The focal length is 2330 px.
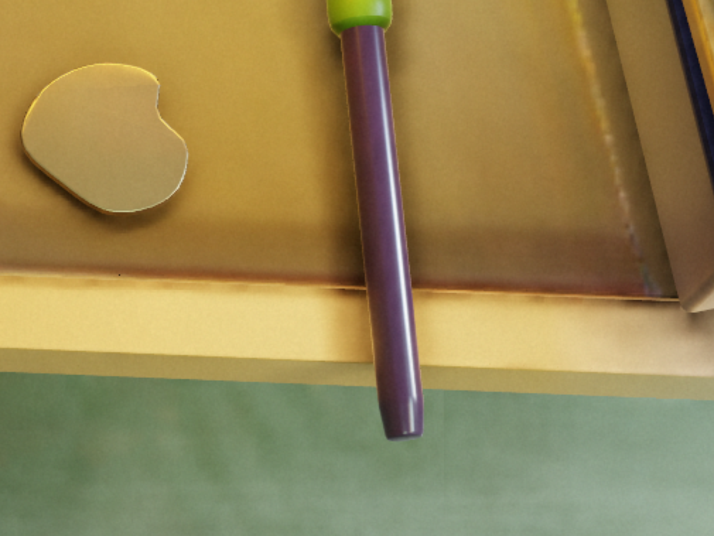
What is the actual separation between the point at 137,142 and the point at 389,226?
0.151ft

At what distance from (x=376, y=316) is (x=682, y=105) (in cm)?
6.2

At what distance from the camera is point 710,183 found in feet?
1.235

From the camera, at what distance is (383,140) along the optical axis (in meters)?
0.401

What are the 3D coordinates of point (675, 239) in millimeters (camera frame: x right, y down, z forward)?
(54, -5, 400)

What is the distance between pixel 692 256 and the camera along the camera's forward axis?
39.2 cm

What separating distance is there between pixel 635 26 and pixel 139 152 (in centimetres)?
8.8

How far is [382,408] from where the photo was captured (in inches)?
15.47

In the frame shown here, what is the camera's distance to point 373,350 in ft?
1.298

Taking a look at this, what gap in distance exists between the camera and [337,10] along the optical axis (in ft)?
1.332

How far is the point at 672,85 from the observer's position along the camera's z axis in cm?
38.7

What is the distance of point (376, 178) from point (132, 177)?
4.2 cm

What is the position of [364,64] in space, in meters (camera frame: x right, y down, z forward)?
(0.001, -0.035, 0.404)

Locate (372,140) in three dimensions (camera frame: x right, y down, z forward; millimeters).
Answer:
(3, -22, 401)

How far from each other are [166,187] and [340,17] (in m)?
0.042

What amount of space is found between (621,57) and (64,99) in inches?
3.87

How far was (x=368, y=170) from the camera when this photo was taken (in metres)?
0.400

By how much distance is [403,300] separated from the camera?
0.396 meters
